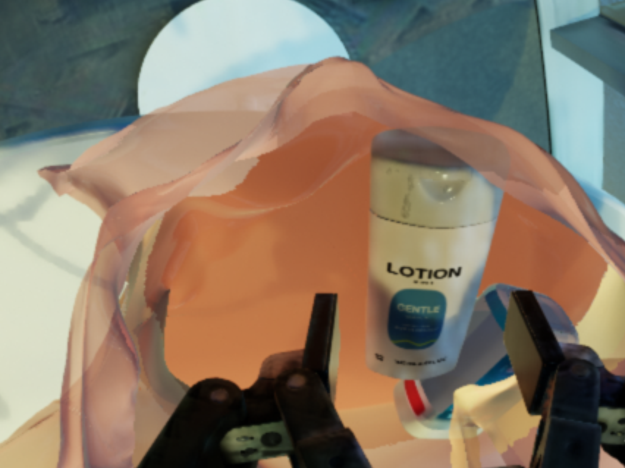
I'd like the distance from the camera to the surface at (x=24, y=392). Measure in mm. -> 244
depth of the white lotion bottle at (x=414, y=308)
Measure in mm. -> 181
Find the depth of the surface at (x=435, y=269). Measure in mm. -> 166
Range to the surface at (x=432, y=2), in mm? -> 1119
Measure the straight-line distance from the white lotion bottle at (x=414, y=308) to the surface at (x=24, y=392). Measure in mm. -> 233
the depth at the surface at (x=407, y=335), in mm? -> 192
